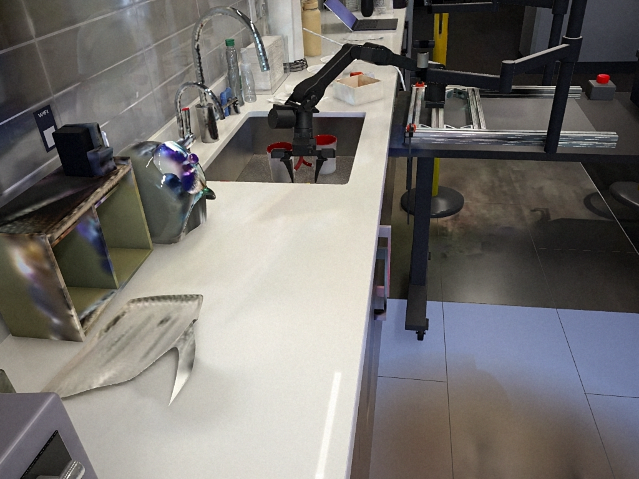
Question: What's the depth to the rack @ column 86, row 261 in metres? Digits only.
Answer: 0.93

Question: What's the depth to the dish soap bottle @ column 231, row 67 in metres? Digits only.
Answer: 1.80

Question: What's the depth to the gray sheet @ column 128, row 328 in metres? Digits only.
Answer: 0.86

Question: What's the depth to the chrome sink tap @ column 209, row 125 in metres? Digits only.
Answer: 1.56

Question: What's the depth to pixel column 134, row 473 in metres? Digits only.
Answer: 0.64

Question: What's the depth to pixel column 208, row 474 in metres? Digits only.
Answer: 0.64

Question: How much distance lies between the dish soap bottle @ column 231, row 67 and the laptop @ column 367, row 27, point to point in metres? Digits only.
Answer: 1.46

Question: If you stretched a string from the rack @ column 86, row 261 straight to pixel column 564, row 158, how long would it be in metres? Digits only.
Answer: 1.28

